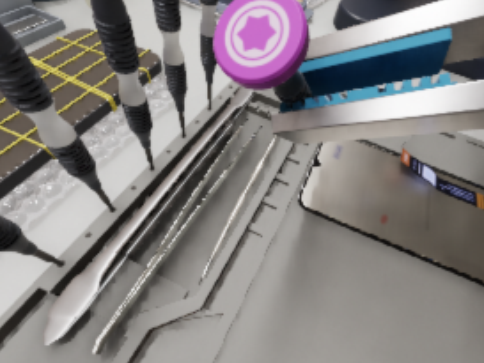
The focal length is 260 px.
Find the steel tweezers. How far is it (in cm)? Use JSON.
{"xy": [107, 330], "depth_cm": 10.3}
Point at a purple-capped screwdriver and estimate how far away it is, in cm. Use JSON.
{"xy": [243, 46], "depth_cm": 5.1}
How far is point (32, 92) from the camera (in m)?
0.069
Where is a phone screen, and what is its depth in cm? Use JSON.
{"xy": [467, 216], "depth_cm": 16.8}
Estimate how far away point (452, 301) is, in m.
0.139
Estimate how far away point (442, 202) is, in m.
0.172
